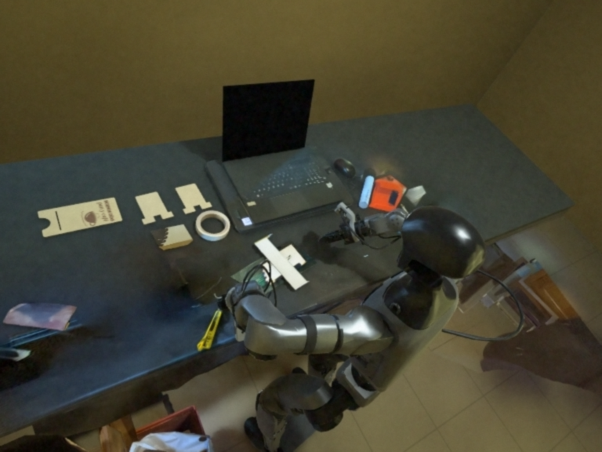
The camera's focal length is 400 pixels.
The yellow utility knife at column 204, row 344 appears at a camera distance of 96.8cm.
The image puts the white strip at column 276, row 257 at a depth of 116.9cm.
The cream masking tape roll at column 215, row 238 sits 115.8cm from the camera.
